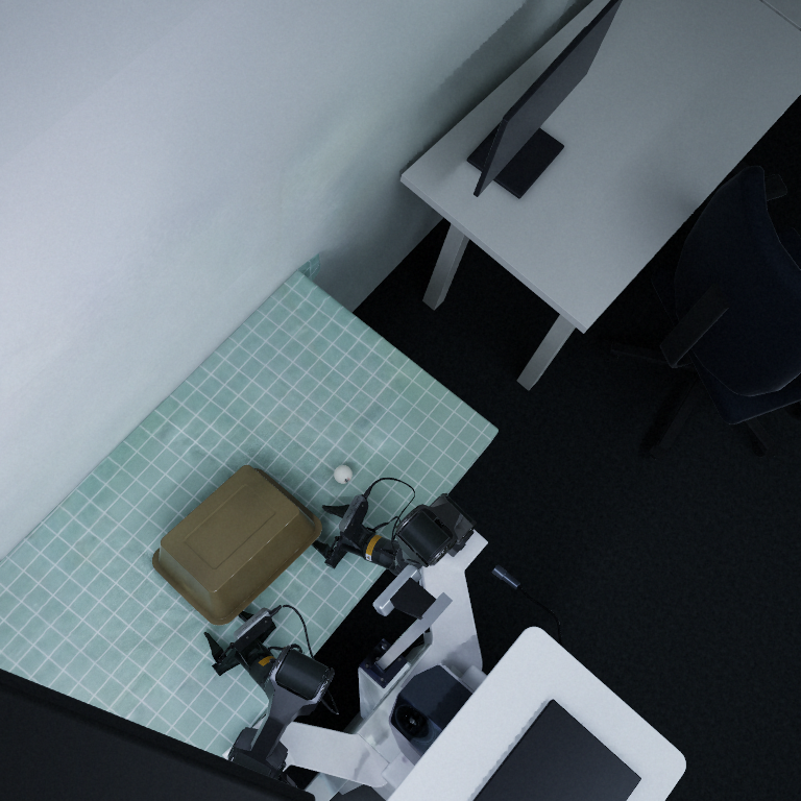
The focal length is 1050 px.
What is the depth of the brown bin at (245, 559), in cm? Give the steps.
True size ≈ 30.1 cm
Opposite edges: (181, 596), (286, 491)
Apparent size = √((286 - 181)² + (596 - 491)²) = 148 px
Distance from the camera = focal length · true size / apparent size = 1050 · 30.1 / 148 = 213.5 cm
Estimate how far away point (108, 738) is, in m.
0.999
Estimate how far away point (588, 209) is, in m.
2.672
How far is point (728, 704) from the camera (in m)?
3.005
